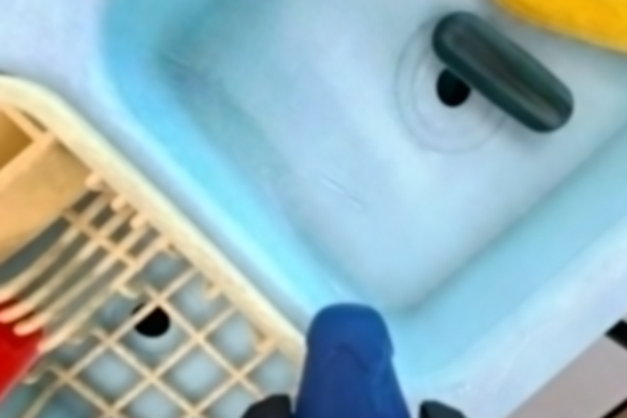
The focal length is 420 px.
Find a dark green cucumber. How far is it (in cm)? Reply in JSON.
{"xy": [501, 85], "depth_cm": 17.2}
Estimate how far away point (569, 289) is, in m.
0.16
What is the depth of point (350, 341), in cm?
10.2
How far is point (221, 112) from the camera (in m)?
0.17
